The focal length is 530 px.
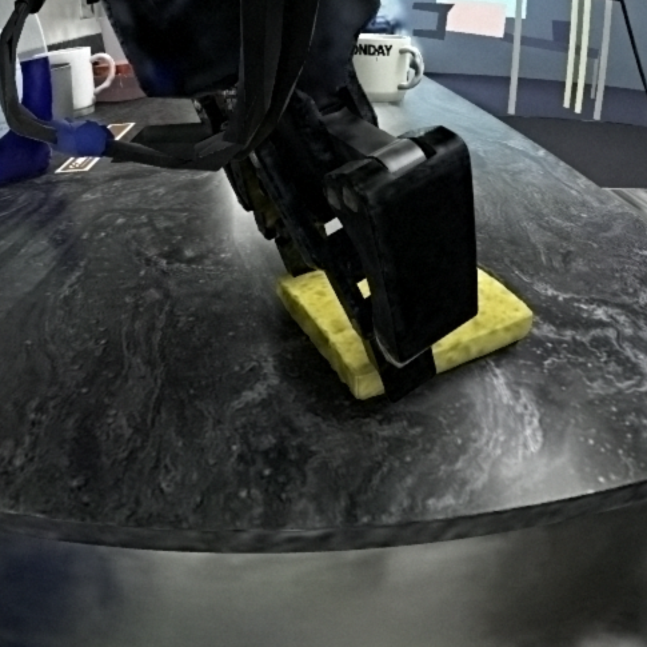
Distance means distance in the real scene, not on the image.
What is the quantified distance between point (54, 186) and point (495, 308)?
355 millimetres

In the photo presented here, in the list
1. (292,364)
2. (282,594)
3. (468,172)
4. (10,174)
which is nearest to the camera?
(468,172)

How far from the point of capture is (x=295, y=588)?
171mm

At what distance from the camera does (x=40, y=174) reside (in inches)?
16.25

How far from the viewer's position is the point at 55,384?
0.19 meters

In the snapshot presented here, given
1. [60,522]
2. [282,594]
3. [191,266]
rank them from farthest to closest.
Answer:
[191,266] > [282,594] > [60,522]

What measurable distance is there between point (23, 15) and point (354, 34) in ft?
0.46

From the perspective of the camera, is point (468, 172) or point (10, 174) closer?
point (468, 172)

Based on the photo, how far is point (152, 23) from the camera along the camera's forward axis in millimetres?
105

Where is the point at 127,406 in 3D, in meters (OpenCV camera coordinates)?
(-0.071, 0.032, 0.184)

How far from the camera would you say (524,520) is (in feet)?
0.51

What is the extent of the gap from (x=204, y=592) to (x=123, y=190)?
302 mm

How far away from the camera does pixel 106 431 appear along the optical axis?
6.82 inches

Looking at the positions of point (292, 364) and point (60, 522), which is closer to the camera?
point (60, 522)

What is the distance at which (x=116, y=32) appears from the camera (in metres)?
0.12

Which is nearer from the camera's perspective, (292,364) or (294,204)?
(294,204)

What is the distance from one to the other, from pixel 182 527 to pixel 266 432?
46 mm

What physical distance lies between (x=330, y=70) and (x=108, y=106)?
679mm

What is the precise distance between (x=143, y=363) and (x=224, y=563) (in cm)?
8.7

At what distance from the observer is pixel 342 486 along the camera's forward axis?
0.521 ft

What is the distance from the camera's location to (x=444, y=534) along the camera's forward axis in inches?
6.03

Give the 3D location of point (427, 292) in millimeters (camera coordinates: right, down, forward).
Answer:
(25, -7, 125)

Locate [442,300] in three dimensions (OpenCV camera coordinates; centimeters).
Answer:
(3.0, -0.5, 13.0)
